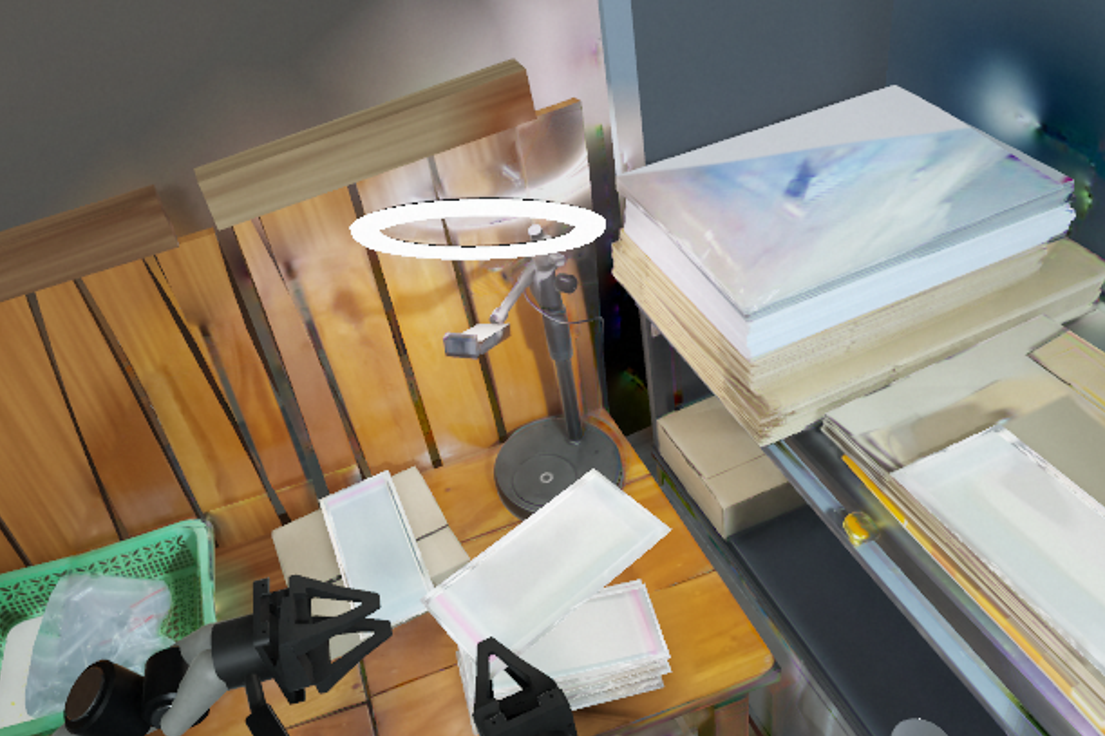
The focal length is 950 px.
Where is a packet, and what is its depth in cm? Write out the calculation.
Location: (523, 575)
Opposite edges: (454, 639), (636, 502)
Size in the image = sqrt((636 - 454)^2 + (639 - 502)^2) = 228 px
Physical size ≈ 20.2 cm
Distance from the camera = focal length * physical size / size in the image = 950 * 20.2 / 228 = 84.2 cm
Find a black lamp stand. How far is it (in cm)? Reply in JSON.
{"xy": [481, 335], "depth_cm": 95.6}
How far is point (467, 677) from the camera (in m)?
1.01
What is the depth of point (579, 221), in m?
0.85
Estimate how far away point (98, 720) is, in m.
0.81
